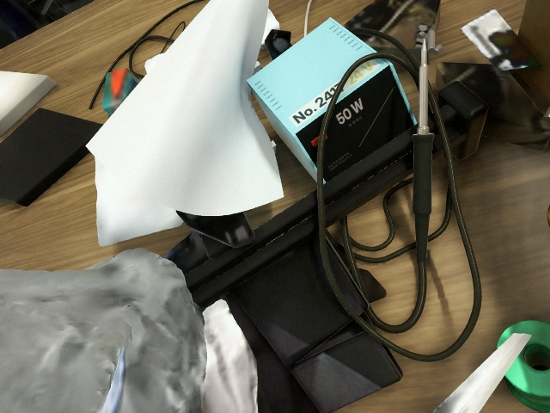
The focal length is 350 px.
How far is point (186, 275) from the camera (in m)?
0.325
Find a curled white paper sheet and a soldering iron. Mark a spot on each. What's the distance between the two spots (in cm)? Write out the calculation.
Curled white paper sheet: pixel (180, 133), depth ≈ 26.9 cm
Soldering iron: pixel (421, 203), depth ≈ 30.0 cm
Gap in the image plane ≈ 20.7 cm
Depth gap = 30.0 - 26.9 = 3.1 cm
Straight-line distance = √(gap in the image plane² + depth gap²) = √(20.7² + 3.1²) = 20.9 cm
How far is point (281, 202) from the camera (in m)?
0.403
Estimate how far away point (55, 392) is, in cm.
15.5
